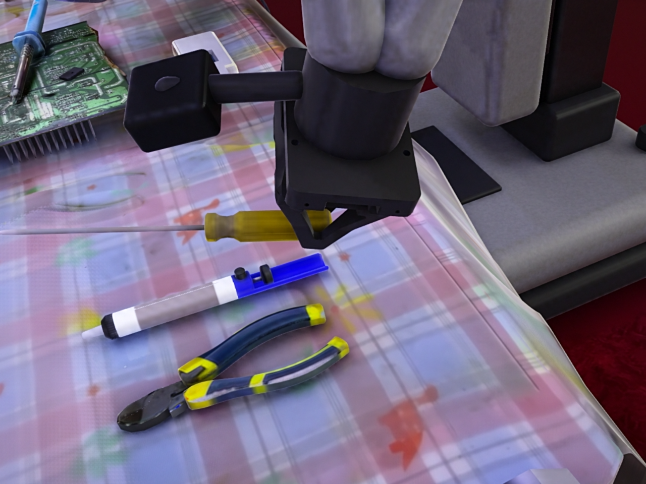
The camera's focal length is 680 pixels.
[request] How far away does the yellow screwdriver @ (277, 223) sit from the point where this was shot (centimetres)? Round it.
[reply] 41 cm
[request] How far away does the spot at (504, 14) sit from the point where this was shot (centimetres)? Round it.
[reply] 84 cm
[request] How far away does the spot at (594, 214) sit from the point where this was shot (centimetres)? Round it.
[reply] 95 cm
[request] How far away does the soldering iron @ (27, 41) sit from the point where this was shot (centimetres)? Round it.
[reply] 79 cm
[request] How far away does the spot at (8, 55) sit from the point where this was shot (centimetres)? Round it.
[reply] 82 cm
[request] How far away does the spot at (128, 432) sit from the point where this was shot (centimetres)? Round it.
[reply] 46 cm
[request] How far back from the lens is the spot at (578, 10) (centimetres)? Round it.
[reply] 93 cm
